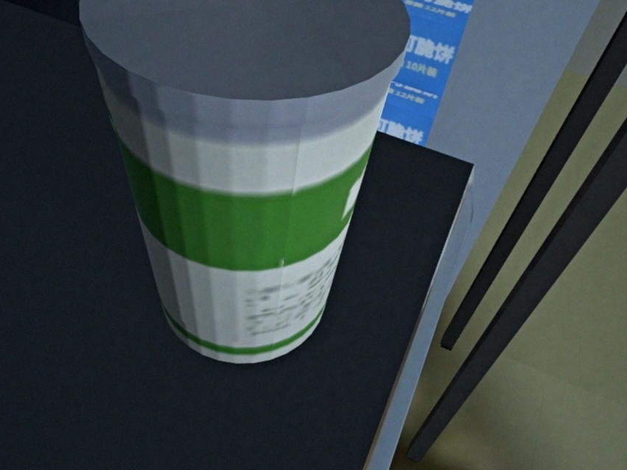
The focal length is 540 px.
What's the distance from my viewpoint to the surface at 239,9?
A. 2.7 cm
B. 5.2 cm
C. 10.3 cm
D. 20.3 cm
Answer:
C.
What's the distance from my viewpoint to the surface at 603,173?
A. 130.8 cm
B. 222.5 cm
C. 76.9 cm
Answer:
C.
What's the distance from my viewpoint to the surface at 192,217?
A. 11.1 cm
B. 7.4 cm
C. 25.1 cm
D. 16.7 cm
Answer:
A.
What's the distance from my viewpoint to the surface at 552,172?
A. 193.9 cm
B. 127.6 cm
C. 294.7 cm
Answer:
B.
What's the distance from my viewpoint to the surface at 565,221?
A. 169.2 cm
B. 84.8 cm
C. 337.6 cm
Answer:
B.
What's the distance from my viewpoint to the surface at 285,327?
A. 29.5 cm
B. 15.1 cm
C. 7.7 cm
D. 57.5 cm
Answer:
B.
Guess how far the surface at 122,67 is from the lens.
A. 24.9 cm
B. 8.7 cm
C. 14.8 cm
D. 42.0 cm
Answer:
B.
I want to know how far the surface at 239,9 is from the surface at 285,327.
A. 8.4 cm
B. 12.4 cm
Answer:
A.
